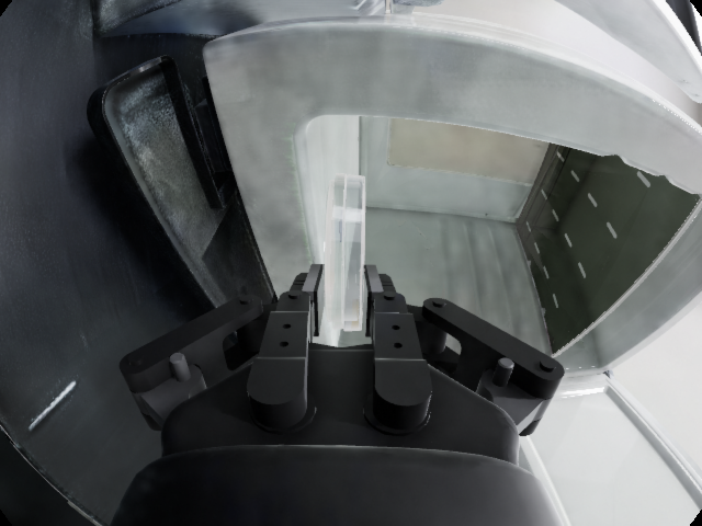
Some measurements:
how far the spot at pixel (666, 320) from gripper fingers
Answer: Something like 35.0 cm.
Say the move that gets the fingers lined up with the spot at pixel (437, 135).
Answer: It needs 12.2 cm to the right and 10.4 cm up.
The spot at pixel (416, 134) relative to the end effector axis, up/down, as seen from the wrist camera?
Answer: It's 10.4 cm up.
find the forward offset of the spot at pixel (437, 135) from the fingertips along the gripper's axis
Answer: The spot at pixel (437, 135): 25.2 cm.
Is the target, the spot at pixel (416, 134), left or right of where the fingers are?
Answer: Right, judging by the image.
How far forward along the tool axis does the spot at pixel (416, 134) sit relative to the gripper's fingertips?
Answer: Roughly 25.6 cm.
